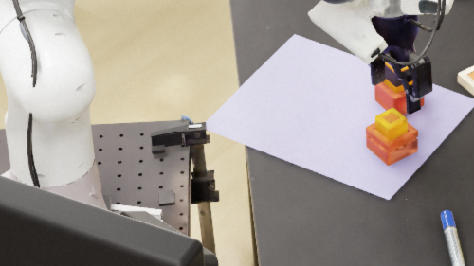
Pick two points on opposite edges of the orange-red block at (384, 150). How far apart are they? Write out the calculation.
Actual size ≈ 6.8 cm
Opposite edges: (368, 149), (415, 152)
Size in pixels = √((415 - 368)² + (152 - 149)²) = 47 px
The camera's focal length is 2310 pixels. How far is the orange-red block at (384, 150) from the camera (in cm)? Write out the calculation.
Distance from the camera = focal length × actual size / size in pixels = 2310 × 6.8 / 47 = 334.2 cm
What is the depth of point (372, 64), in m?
3.304
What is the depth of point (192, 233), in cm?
431.1
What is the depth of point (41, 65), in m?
2.836
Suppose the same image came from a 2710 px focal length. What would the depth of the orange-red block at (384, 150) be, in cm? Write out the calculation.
Distance from the camera = focal length × actual size / size in pixels = 2710 × 6.8 / 47 = 392.1 cm
